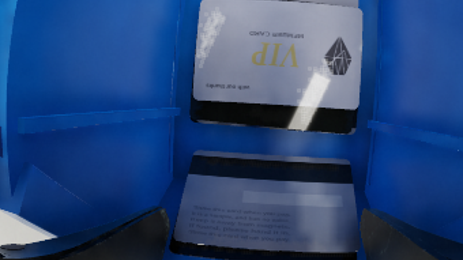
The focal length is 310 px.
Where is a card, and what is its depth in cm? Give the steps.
Pixel: (234, 30)
Edges: (196, 47), (360, 57)
Size in the image = √((360 - 196)² + (57 - 47)²) = 164 px
True size ≈ 8.5 cm
Distance = focal length × true size / size in the image = 310 × 8.5 / 164 = 16.1 cm
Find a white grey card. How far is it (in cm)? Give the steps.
Pixel: (285, 192)
Edges: (182, 197), (356, 207)
Size in the image = √((356 - 182)² + (207 - 197)²) = 174 px
True size ≈ 8.6 cm
Distance = focal length × true size / size in the image = 310 × 8.6 / 174 = 15.3 cm
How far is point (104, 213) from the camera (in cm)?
10.1
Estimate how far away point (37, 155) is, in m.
0.067
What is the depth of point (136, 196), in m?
0.127
